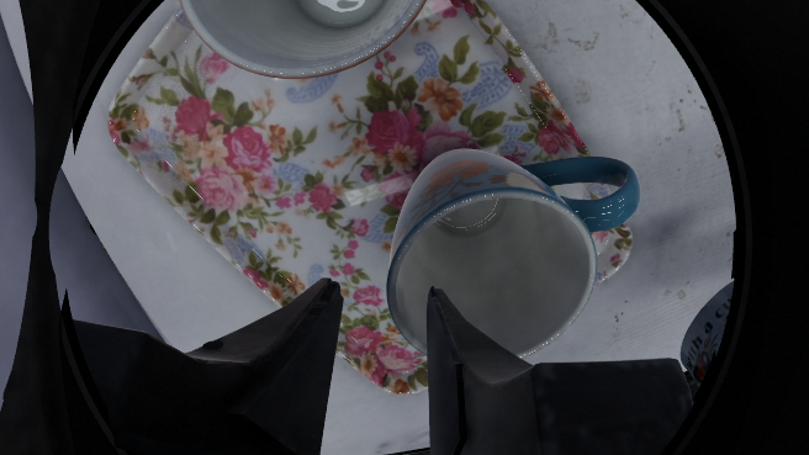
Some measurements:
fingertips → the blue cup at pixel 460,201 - 3.9 cm.
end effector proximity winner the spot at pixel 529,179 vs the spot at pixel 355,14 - The spot at pixel 529,179.
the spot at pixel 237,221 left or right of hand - Left.
